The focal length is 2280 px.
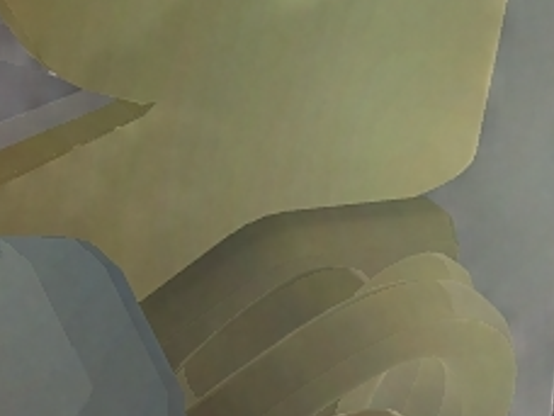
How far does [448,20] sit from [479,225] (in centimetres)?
5.4

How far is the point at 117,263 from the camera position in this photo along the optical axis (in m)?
0.250

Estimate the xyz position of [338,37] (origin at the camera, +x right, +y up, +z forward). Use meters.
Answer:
(0.006, 0.017, 0.233)

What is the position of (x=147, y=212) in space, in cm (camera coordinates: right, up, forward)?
(-1.4, -0.1, 24.4)

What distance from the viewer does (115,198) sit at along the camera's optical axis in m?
0.238

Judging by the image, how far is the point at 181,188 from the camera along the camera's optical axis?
0.797 ft

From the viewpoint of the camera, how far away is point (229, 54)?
0.227 meters

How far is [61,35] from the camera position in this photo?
211 mm

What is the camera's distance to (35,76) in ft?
0.708

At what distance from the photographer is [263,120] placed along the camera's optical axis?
239mm

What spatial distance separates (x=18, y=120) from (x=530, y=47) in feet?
0.211

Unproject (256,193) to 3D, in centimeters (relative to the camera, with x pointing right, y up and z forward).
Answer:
(-0.2, 0.2, 25.1)

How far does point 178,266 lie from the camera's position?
10.09 inches

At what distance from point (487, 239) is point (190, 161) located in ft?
0.213

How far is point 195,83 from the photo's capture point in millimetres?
228

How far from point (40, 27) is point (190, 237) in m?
0.049

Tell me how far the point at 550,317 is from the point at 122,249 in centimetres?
9.2
